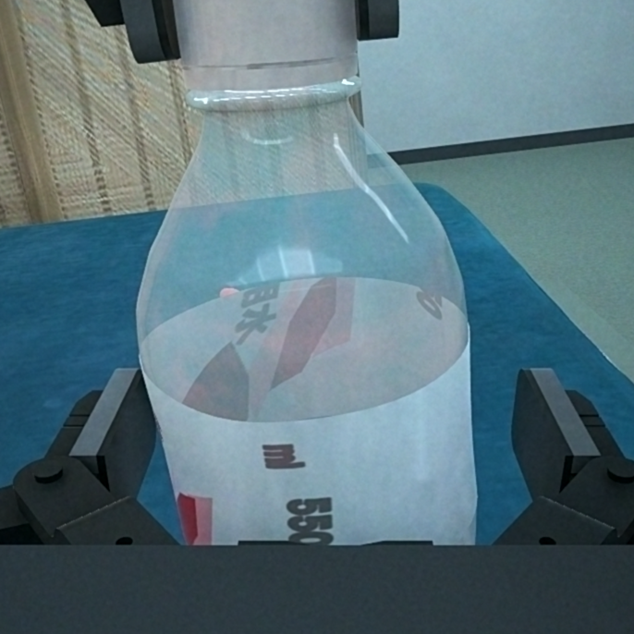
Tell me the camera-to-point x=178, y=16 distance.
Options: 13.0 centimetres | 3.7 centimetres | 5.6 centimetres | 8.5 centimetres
13.0 centimetres
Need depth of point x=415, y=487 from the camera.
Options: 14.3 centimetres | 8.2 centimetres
14.3 centimetres
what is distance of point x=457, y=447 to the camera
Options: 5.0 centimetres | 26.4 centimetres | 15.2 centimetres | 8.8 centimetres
15.2 centimetres
